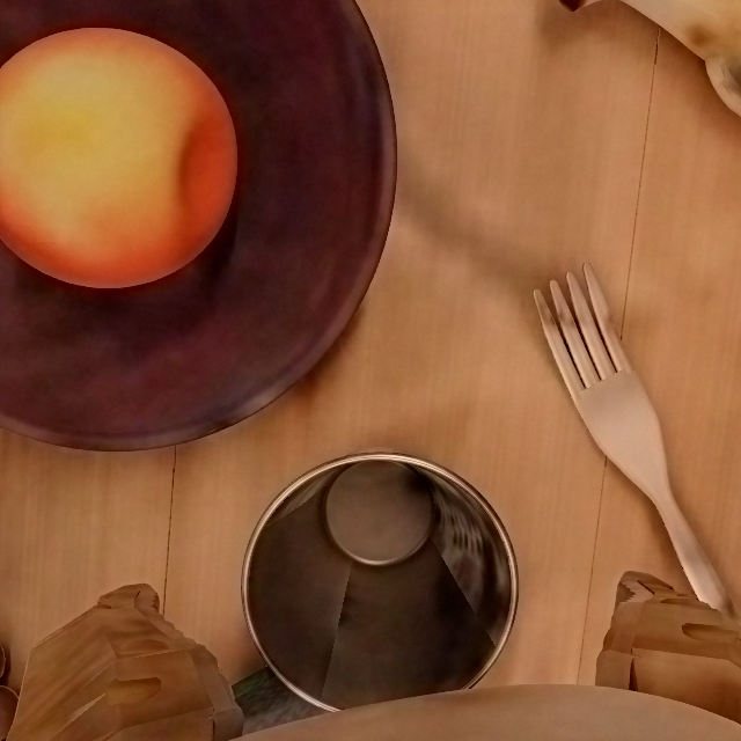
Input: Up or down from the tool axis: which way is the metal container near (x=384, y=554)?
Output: Down.
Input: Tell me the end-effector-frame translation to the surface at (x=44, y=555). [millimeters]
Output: 117 millimeters left, then 17 millimeters down, then 93 millimeters forward.
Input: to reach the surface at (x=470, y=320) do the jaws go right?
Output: Yes.
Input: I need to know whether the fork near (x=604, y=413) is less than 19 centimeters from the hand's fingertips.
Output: Yes.
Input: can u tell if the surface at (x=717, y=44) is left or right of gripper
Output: Right.
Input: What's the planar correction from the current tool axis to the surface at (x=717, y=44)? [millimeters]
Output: 105 millimeters right, then 151 millimeters up.
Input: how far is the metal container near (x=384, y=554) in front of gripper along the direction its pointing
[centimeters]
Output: 8.9 centimeters.
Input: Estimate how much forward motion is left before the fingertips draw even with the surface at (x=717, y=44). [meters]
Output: 0.070 meters.
